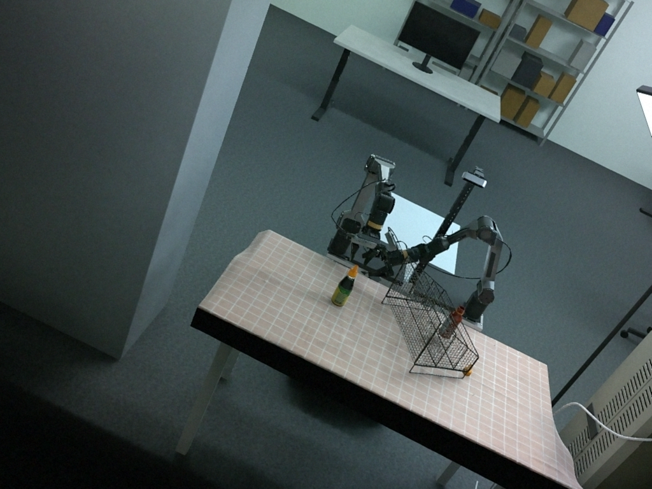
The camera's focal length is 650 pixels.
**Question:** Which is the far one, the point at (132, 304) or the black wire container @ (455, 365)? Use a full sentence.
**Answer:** Of the point at (132, 304) and the black wire container @ (455, 365), the camera is farther from the point at (132, 304).

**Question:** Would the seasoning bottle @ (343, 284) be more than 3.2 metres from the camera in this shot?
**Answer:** No

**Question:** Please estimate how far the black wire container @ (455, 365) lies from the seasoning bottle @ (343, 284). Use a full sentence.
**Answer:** Going straight from the black wire container @ (455, 365) to the seasoning bottle @ (343, 284) covers 0.48 metres.

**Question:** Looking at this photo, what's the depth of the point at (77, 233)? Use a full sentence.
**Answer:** Relative to the camera, the point at (77, 233) sits at a depth of 2.47 metres.

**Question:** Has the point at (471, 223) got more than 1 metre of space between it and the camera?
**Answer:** Yes

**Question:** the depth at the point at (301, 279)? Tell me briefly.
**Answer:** The point at (301, 279) is at a depth of 2.40 metres.

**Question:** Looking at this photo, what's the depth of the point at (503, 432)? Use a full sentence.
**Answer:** The estimated depth of the point at (503, 432) from the camera is 2.16 metres.

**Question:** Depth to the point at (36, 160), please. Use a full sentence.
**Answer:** From where the picture was taken, the point at (36, 160) is about 2.36 metres away.

